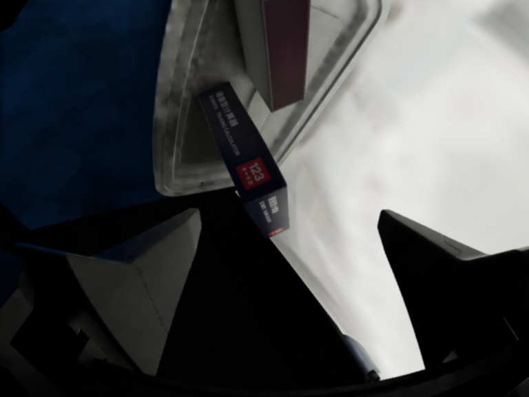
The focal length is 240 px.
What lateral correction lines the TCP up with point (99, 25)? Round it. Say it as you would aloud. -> Left: six inches
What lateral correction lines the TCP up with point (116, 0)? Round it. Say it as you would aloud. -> Left: five inches
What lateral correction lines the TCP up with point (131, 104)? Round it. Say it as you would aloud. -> Left: six inches
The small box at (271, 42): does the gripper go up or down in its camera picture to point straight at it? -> Up
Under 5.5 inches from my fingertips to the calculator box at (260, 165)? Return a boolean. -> True
